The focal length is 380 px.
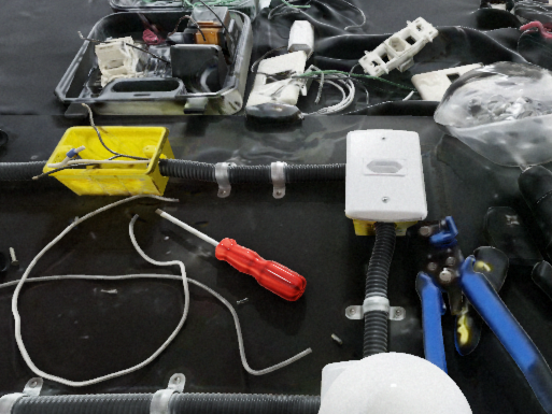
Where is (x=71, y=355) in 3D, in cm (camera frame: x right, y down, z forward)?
(-16.7, 13.1, 35.6)

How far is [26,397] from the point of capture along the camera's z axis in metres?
0.324

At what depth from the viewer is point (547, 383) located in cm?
23.1

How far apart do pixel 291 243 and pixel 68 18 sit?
2.127 ft

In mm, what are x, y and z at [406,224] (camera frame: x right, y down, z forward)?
(131, 18, 352)

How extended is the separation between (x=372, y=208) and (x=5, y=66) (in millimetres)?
652

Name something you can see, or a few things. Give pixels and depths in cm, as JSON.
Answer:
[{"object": "fixed grey conduit", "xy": [246, 404], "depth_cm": 27.9}, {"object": "blue wire stripper", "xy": [426, 248], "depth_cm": 33.4}, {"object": "yellow wall box", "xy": [97, 148], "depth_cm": 50.1}, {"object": "electrical box", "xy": [388, 167], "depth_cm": 37.7}]

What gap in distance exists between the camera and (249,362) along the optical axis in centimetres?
31.9

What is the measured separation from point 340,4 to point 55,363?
0.689 m

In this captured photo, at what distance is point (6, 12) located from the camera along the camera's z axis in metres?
0.841

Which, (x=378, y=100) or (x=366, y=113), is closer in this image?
(x=366, y=113)

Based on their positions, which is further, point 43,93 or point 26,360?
point 43,93

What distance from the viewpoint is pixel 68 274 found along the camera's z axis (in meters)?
0.413

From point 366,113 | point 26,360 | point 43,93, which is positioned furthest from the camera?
point 43,93

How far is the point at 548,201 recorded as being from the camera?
322 millimetres

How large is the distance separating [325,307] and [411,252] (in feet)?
0.314

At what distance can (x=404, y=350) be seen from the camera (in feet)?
0.976

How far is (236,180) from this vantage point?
44.3 centimetres
